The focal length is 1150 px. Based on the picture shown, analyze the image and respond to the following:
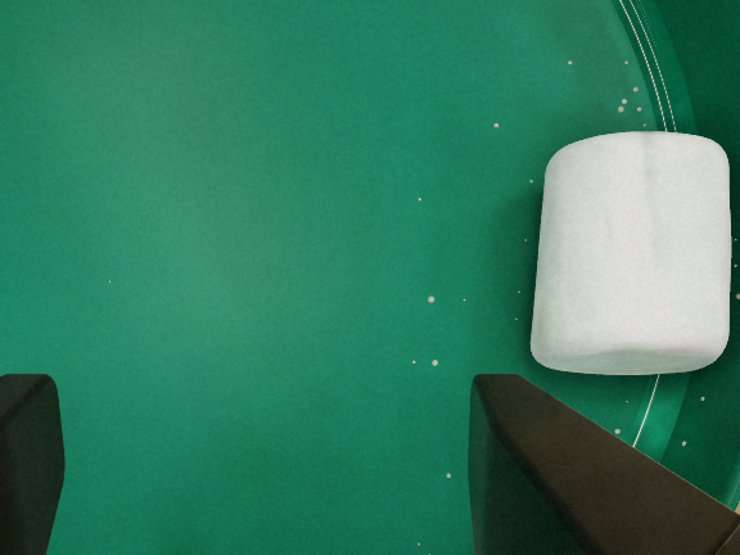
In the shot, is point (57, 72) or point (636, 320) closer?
point (636, 320)

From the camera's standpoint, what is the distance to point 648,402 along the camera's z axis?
0.176 metres

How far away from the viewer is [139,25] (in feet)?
0.572

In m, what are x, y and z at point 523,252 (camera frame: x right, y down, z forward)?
(0.023, -0.004, 0.176)

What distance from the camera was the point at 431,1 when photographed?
0.586 feet

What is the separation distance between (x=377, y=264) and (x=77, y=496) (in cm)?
5.5

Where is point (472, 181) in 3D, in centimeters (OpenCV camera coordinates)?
(1.6, -1.5, 17.6)

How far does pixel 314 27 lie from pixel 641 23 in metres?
0.051

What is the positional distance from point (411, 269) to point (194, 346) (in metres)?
0.034

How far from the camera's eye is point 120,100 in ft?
0.567

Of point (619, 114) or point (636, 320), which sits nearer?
point (636, 320)

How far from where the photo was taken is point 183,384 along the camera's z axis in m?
0.169

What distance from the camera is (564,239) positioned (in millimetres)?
155

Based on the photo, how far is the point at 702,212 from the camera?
152 mm

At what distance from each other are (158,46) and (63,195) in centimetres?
2.7

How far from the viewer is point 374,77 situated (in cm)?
17.6
